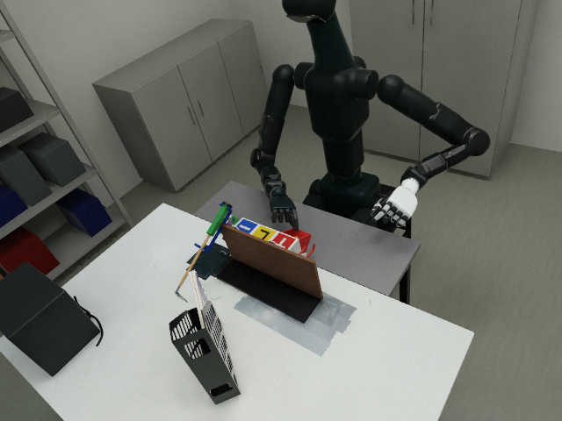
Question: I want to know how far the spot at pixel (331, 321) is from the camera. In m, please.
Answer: 1.20

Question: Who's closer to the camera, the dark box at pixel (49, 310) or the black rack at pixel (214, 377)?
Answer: black rack

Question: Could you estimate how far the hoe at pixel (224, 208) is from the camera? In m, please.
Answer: 1.31

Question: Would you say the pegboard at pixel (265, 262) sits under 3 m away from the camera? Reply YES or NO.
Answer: YES

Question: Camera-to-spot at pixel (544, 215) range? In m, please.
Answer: 2.29

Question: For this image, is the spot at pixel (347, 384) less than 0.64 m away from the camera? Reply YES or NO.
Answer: NO

